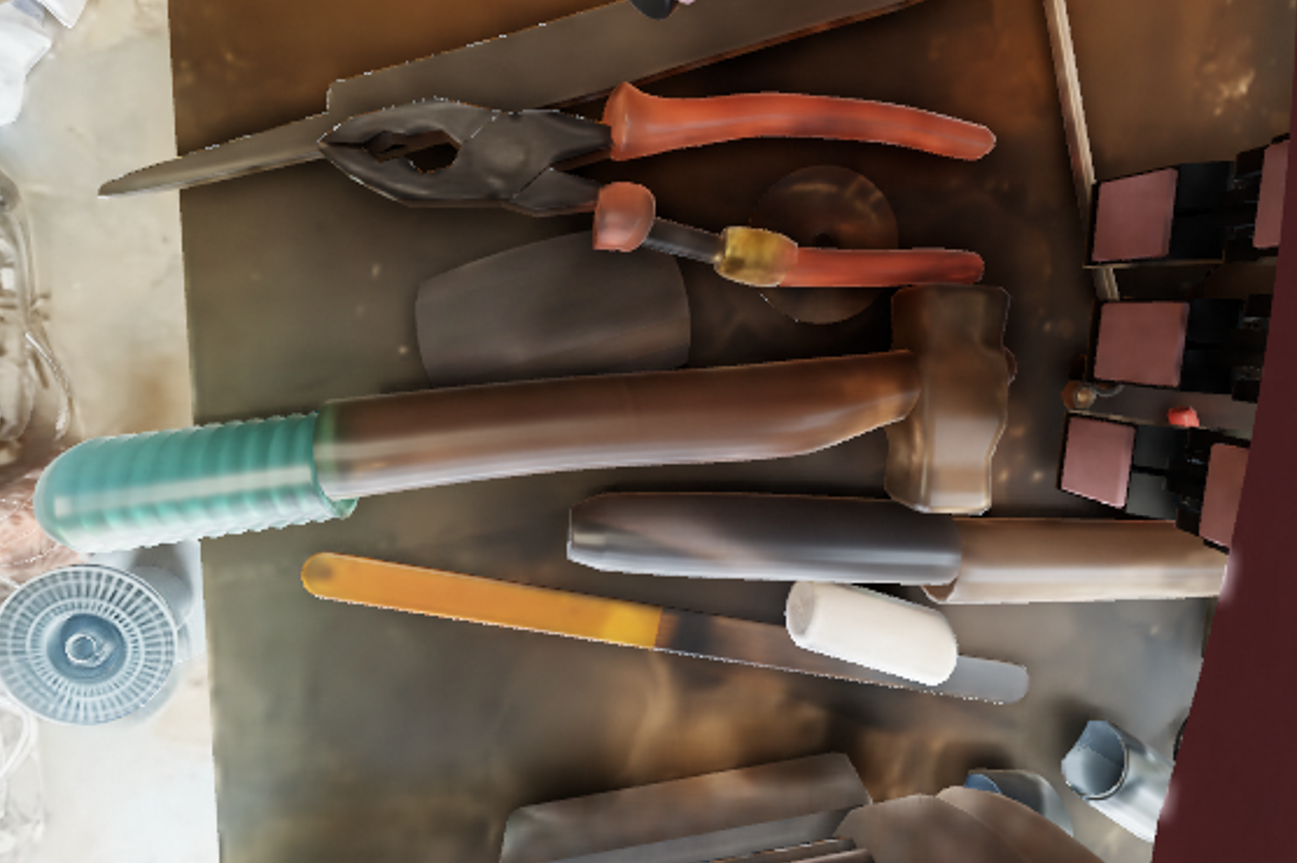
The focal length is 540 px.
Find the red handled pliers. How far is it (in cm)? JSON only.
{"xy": [488, 145], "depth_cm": 16.1}
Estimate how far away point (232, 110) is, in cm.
17.2
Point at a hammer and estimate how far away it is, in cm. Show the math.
Location: (810, 409)
Edge pixels: (98, 436), (1007, 395)
Size in the image = sqrt((1007 - 98)**2 + (436 - 395)**2) = 910 px
Physical size ~ 27.5 cm
Depth = focal length * physical size / size in the image = 540 * 27.5 / 910 = 16.3 cm
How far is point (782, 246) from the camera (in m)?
0.168
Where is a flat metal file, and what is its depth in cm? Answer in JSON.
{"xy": [582, 68], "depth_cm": 17.0}
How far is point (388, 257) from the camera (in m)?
0.179
